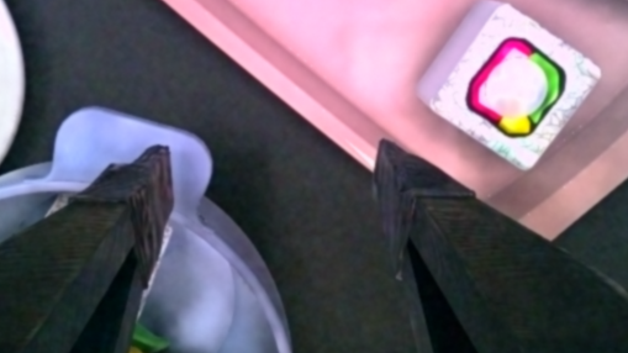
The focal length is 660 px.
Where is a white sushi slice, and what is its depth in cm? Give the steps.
Pixel: (491, 90)
Endpoints: (449, 40), (565, 123)
Span in the image = sqrt((565 - 449)**2 + (123 - 40)**2) = 143 px
Physical span ~ 4.1 cm
Distance from the camera = focal length * physical span / span in the image = 660 * 4.1 / 143 = 18.9 cm
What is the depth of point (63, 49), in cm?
21.4
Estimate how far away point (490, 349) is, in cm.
8.7
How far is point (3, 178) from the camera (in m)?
0.175
